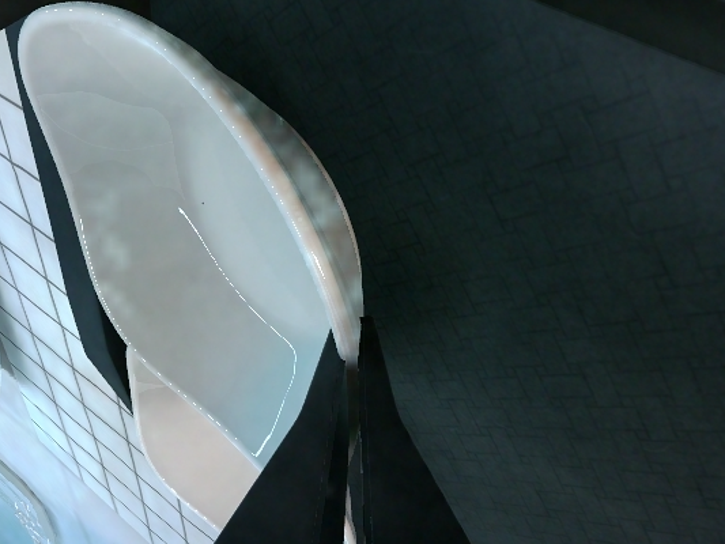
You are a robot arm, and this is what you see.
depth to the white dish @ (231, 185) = 187 millimeters
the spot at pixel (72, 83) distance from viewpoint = 176 millimeters
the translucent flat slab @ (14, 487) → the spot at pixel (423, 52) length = 795 millimeters
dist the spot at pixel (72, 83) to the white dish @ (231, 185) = 48 millimeters
